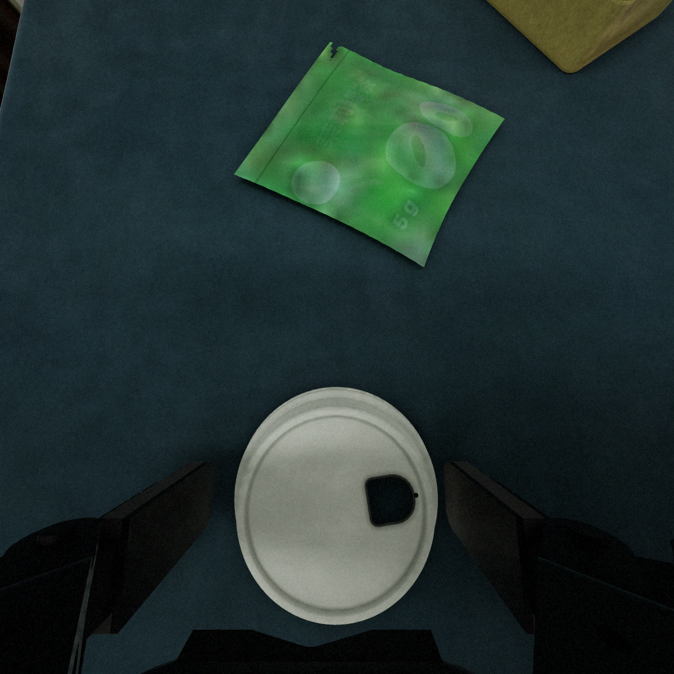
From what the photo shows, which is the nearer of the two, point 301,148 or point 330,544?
point 330,544

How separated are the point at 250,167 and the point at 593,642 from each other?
6.09 inches

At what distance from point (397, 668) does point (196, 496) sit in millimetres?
75

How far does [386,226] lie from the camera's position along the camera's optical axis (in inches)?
4.24

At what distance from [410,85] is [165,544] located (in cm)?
20.5

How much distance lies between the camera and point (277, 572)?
0.081m

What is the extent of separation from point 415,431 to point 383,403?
0.055 ft

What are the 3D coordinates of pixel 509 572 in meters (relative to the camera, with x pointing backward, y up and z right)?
(-0.056, -0.054, 0.040)

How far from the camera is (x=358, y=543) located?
0.270 ft

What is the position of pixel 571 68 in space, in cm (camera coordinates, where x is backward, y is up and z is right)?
(-12.0, 13.7, 12.0)

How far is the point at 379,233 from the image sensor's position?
10.8 centimetres

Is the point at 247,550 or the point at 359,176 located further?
the point at 359,176

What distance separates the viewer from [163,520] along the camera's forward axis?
6.5 centimetres

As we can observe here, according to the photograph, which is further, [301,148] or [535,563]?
[301,148]

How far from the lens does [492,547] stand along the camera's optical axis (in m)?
0.062

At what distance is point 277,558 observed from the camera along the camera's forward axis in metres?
0.082

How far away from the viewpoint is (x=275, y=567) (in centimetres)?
8.2

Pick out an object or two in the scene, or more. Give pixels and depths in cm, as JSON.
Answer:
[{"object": "green packet", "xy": [376, 180], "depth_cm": 10.7}]
